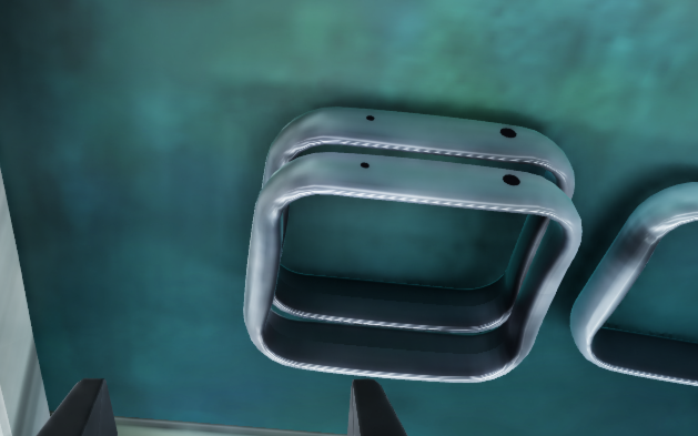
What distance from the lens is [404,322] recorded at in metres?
0.141

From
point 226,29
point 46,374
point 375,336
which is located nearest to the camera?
point 226,29

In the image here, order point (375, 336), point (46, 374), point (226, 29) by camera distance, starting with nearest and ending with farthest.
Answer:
point (226, 29) → point (375, 336) → point (46, 374)

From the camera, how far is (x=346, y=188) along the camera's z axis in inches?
4.29

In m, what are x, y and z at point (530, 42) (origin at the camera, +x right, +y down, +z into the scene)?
(0.025, -0.024, 0.118)

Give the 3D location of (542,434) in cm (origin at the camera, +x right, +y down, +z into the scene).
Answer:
(4.0, 4.5, 17.9)

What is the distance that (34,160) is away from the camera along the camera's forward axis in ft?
0.419

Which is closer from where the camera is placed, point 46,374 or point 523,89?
point 523,89

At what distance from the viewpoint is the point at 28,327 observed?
14.8cm

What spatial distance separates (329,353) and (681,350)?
6.8cm

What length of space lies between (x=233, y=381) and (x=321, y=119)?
6.8cm

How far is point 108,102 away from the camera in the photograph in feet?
0.398

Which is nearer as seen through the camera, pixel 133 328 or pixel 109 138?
pixel 109 138

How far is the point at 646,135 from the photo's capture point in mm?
130

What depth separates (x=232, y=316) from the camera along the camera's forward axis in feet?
0.500

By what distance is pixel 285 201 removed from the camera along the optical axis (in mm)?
110

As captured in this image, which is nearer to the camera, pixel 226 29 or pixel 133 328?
pixel 226 29

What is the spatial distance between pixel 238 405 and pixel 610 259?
0.078 meters

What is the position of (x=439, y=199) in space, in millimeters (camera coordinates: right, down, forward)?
(12, -2, 110)

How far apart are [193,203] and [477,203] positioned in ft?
0.157

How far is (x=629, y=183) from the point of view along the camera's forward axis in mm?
136
